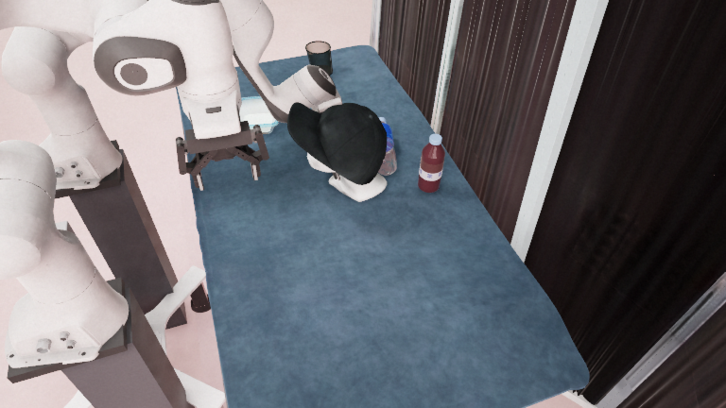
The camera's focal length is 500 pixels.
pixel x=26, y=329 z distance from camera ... 91.2 cm
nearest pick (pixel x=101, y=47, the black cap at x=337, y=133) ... pixel x=101, y=47
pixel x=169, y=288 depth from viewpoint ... 167.9 cm
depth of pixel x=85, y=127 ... 121.8 cm
